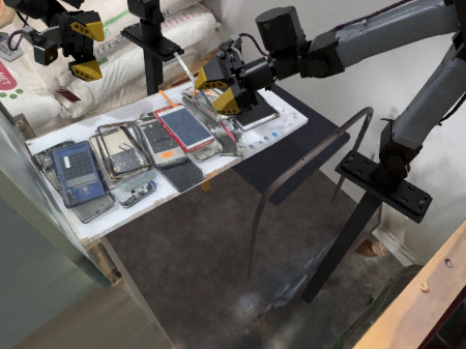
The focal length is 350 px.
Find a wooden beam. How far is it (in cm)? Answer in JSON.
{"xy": [443, 280], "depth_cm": 64.8}
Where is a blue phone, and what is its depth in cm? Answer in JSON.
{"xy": [80, 175], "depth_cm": 70.3}
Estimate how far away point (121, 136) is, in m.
0.797
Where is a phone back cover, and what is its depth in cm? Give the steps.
Pixel: (118, 141)
Endpoints: (110, 154), (135, 143)
Size in pixels = √((135 − 110)² + (154 − 143)²) = 27 px
True size ≈ 5.9 cm
Distance from the camera = focal length × true size ÷ size in pixels = 350 × 5.9 ÷ 27 = 76.5 cm
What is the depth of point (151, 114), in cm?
87.2
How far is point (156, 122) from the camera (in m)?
0.840
